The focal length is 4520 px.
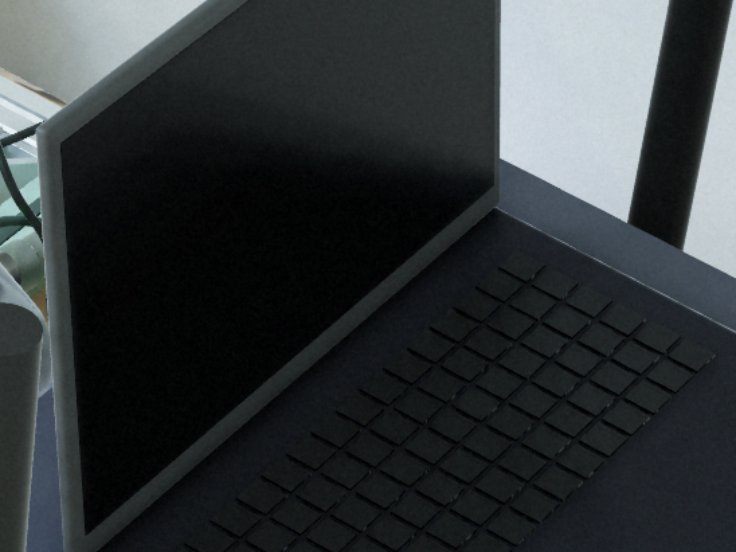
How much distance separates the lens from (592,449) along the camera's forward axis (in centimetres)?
214.3

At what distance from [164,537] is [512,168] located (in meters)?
0.361

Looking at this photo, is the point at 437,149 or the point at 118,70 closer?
the point at 118,70

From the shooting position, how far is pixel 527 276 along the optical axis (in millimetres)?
2234

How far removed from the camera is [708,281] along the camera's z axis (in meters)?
2.283

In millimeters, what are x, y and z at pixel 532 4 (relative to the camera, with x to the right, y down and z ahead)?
(102, -169, 2810)

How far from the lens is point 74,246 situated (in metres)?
1.951

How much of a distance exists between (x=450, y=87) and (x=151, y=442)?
25.2 centimetres

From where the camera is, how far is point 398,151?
216.6 centimetres

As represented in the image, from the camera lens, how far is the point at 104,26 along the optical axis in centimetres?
303.5

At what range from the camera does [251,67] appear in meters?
2.026

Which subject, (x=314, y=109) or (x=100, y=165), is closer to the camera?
(x=100, y=165)

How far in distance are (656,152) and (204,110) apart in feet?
1.310

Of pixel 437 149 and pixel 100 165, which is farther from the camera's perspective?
pixel 437 149

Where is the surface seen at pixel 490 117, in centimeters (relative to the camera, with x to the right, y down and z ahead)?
(6.1, -7.8, 223.4)

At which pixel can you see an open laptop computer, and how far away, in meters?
(588, 486), 2.124 meters

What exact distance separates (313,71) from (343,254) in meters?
0.117

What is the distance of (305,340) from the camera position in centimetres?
215.1
